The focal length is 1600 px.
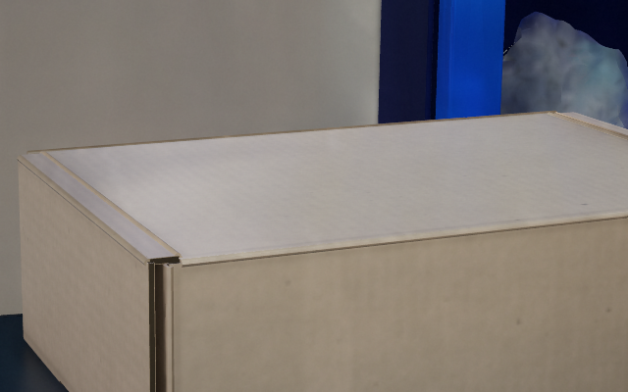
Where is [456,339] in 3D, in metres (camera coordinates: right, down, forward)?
(0.034, 0.034, 0.376)

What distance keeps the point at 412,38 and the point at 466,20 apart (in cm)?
14.3

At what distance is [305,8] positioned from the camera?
6.534 ft

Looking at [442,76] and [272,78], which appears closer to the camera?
[272,78]

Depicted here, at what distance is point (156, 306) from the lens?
350 mm

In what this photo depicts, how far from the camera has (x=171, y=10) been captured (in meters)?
1.94

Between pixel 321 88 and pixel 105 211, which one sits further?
pixel 321 88

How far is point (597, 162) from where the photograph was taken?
442 mm

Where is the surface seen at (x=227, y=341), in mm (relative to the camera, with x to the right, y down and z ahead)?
(-19, 32, 352)

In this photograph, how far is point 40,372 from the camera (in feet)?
1.41

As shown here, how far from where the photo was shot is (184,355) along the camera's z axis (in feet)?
1.14

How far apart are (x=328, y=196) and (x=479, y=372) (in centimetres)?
5.8

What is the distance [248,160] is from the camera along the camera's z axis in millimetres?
438

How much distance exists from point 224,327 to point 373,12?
5.559ft

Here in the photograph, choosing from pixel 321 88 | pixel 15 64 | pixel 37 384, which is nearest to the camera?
pixel 37 384

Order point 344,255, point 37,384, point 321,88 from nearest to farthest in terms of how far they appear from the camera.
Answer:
point 344,255 → point 37,384 → point 321,88

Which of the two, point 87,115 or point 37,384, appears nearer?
point 37,384

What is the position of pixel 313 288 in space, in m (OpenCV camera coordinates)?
(0.000, 0.021, 0.357)

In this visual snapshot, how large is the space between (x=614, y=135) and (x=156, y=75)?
1.51m

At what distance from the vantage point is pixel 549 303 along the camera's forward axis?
15.16 inches

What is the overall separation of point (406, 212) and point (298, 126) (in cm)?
164.5

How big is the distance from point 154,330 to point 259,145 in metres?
0.12

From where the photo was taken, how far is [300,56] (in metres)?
2.00
